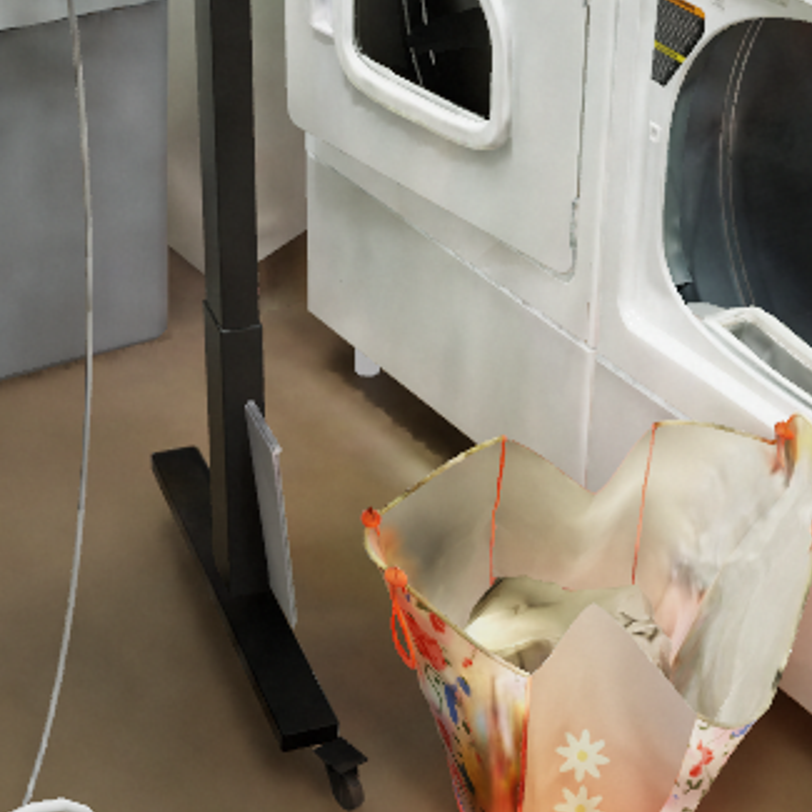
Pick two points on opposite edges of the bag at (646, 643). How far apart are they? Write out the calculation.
Real span ≈ 42.1 cm
Endpoints: (431, 709), (809, 594)
Span in the image = sqrt((809 - 431)^2 + (709 - 594)^2) = 395 px
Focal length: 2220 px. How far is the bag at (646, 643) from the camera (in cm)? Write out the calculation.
Distance from the camera = focal length * real span / span in the image = 2220 * 42.1 / 395 = 236.6 cm
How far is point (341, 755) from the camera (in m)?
2.465
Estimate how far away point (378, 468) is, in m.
3.097
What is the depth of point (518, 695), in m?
2.325
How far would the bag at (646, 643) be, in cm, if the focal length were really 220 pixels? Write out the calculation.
Distance from the camera = focal length * real span / span in the image = 220 * 42.1 / 395 = 23.4 cm
